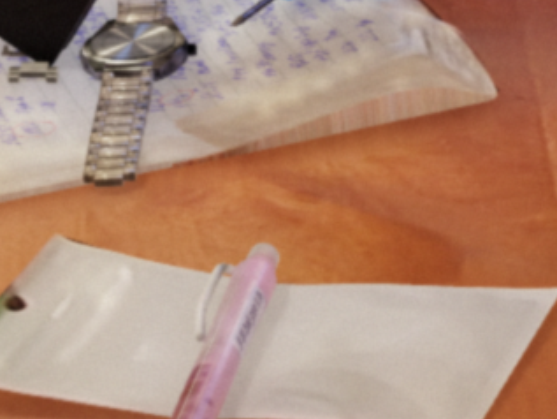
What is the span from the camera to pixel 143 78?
1.36 meters

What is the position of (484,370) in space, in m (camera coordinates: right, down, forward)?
(0.049, 0.038, 1.189)

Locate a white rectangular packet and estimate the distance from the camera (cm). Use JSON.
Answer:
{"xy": [376, 372], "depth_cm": 119.3}

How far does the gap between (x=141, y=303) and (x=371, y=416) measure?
88mm

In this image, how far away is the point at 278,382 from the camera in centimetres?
119.6

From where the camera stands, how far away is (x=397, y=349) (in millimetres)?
1203

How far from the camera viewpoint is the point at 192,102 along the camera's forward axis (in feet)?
4.44

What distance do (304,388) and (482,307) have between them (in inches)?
2.21

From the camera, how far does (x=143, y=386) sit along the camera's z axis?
1.20 meters

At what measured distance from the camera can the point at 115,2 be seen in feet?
4.65

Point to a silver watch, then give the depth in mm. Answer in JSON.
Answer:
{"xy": [115, 62], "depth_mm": 1367}

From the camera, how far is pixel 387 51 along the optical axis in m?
1.35

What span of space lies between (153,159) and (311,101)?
4.7 cm

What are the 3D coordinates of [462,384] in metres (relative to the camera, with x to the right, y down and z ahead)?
(0.044, 0.041, 1.184)

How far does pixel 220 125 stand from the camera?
1.34m

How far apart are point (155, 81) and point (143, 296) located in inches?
5.66
